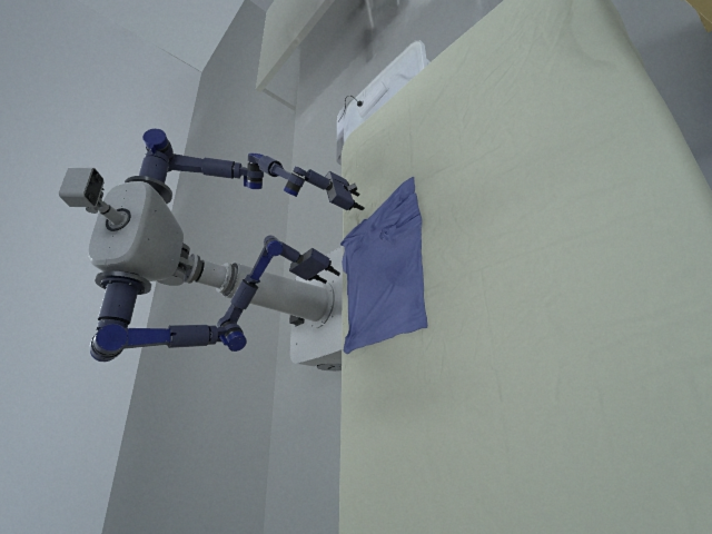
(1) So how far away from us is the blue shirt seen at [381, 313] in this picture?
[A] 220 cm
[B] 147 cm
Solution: B
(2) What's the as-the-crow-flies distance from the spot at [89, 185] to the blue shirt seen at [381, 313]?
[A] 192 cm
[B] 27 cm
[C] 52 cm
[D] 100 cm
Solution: D
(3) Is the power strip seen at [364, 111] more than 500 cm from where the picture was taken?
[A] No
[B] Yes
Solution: A
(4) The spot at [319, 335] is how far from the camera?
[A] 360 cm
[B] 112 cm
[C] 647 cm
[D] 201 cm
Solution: D
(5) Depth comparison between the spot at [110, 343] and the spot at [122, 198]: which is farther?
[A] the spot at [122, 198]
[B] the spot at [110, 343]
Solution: A
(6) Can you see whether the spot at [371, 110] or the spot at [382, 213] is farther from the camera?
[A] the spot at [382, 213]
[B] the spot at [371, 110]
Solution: B
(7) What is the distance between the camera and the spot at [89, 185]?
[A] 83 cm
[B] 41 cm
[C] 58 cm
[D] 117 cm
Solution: D
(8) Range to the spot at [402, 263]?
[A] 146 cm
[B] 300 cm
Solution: A
